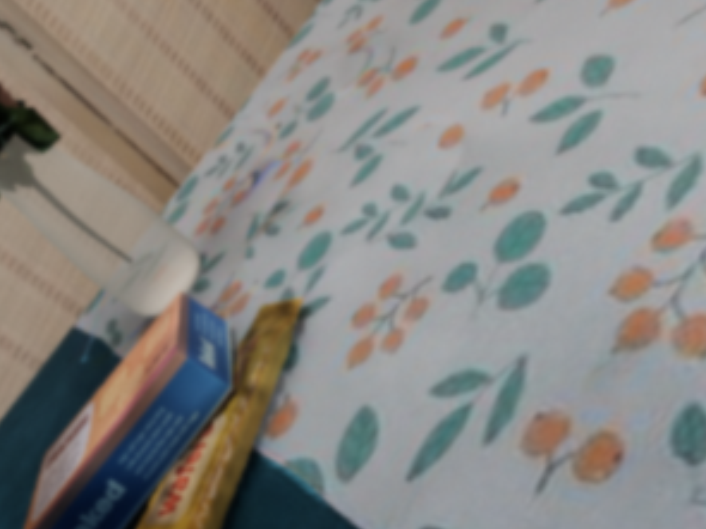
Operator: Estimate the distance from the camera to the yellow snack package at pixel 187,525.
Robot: 463 millimeters from the camera.
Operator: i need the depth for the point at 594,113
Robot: 494 millimeters.
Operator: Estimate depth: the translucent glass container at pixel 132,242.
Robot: About 664 millimeters from the camera.
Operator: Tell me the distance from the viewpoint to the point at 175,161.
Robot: Its depth is about 1090 millimeters.
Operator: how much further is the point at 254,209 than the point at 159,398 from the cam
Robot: That's about 205 millimeters.
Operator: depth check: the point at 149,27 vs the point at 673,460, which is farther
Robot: That's the point at 149,27.
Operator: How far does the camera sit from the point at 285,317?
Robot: Approximately 552 millimeters.
